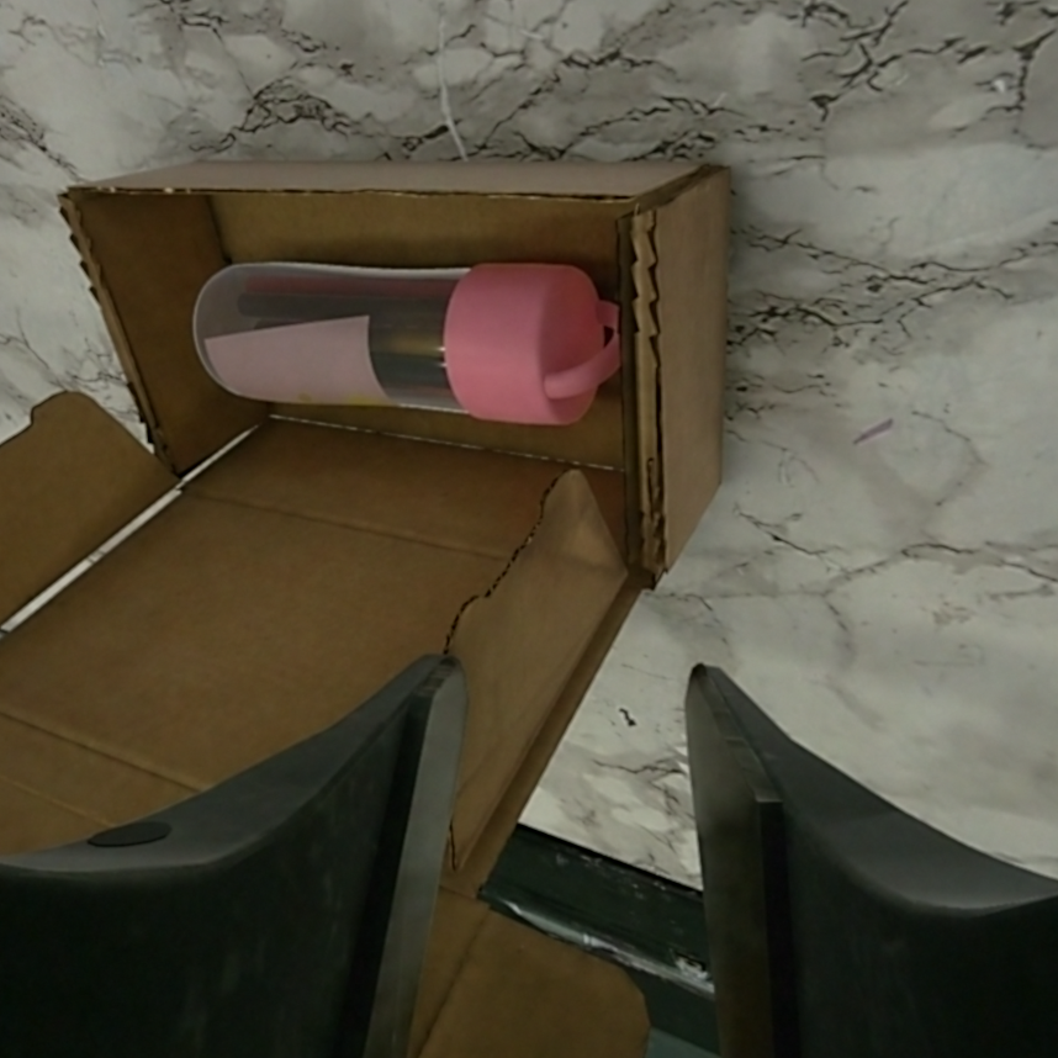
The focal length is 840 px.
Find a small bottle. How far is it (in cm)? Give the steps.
Location: (273, 305)
Endpoints: (329, 404), (334, 266)
Size in the image = sqrt((334 - 329)^2 + (404 - 266)^2) = 138 px
Physical size: about 4.0 cm
Distance = focal length * physical size / size in the image = 840 * 4.0 / 138 = 24.3 cm
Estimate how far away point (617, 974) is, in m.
0.14
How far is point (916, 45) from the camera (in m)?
0.18
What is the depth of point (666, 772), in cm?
33.8
